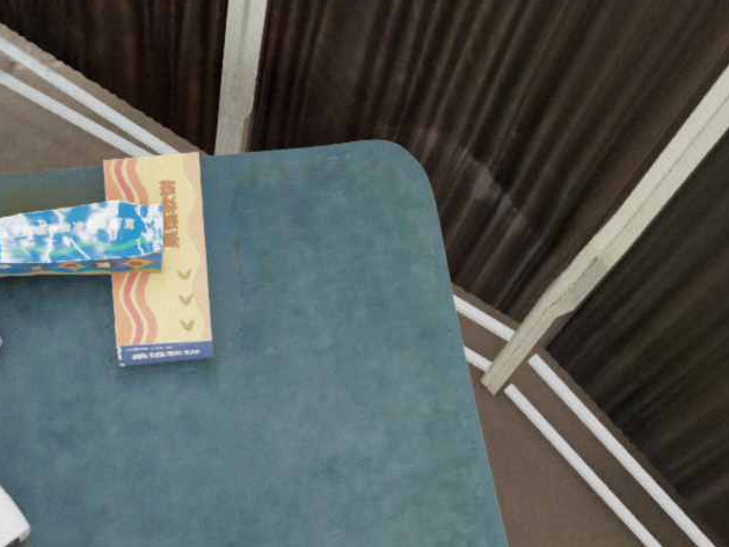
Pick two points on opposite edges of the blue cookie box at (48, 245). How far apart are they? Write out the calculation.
Physical span: about 6.3 cm
Edges: (48, 209), (49, 274)
Span in the image = sqrt((49 - 48)^2 + (274 - 209)^2) = 65 px
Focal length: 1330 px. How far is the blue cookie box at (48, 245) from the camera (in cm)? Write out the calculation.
Distance from the camera = focal length * physical span / span in the image = 1330 * 6.3 / 65 = 128.9 cm
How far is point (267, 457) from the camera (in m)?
1.281
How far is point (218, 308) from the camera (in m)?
1.324
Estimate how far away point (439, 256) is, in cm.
139.4
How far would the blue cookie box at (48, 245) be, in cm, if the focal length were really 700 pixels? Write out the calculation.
Distance from the camera = focal length * physical span / span in the image = 700 * 6.3 / 65 = 67.8 cm
